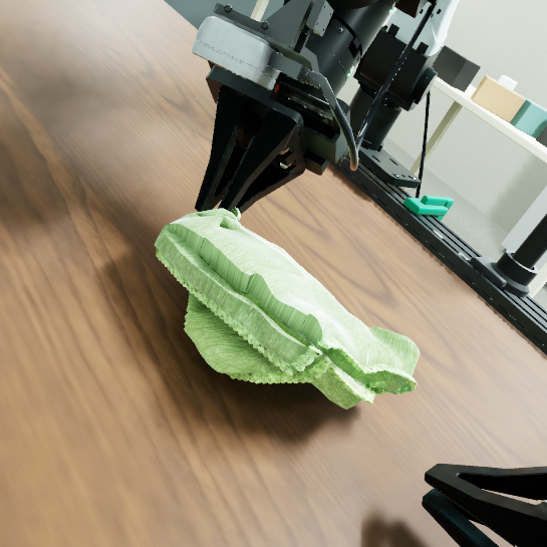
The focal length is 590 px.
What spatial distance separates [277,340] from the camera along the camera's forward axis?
0.292 m

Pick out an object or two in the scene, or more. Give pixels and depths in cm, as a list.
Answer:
- light green cloth (294, 320): 30.5 cm

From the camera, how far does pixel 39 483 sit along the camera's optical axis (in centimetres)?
23.9

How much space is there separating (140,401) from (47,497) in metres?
0.070

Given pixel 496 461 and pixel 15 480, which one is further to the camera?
pixel 496 461

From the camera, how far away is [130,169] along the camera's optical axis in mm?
496

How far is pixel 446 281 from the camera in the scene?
62.6 cm

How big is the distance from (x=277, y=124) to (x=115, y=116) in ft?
0.843

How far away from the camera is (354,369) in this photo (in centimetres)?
32.5

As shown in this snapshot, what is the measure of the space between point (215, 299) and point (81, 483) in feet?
0.372

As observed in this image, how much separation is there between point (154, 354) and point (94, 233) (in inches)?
4.41

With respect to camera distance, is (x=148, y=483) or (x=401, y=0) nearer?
(x=148, y=483)

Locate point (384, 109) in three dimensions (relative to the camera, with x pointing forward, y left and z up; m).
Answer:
(0.728, -0.138, 0.202)

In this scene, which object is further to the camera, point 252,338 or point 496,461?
point 496,461

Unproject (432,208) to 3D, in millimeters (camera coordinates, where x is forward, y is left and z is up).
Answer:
(715, -194, 80)

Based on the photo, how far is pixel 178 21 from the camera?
40.08 inches

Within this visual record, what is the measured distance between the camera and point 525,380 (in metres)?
0.521

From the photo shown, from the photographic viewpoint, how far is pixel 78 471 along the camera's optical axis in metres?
0.251
